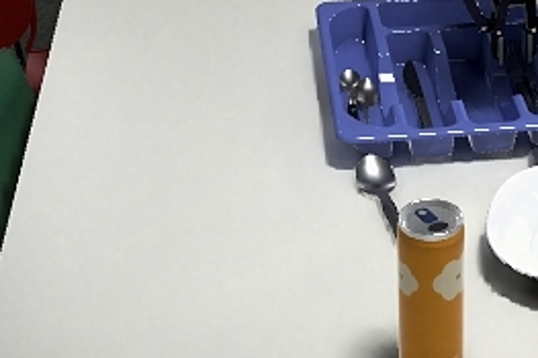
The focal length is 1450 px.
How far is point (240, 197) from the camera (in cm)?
154.2
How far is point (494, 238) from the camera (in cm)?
139.9
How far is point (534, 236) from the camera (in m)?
1.460
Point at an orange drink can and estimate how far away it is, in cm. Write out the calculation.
Pixel: (424, 295)
Edges: (396, 290), (464, 290)
Span in pixels = 464 - 396 = 68 px
Physical span ~ 5.8 cm
Distance = focal length * physical span / span in pixels = 1450 * 5.8 / 68 = 123.7 cm
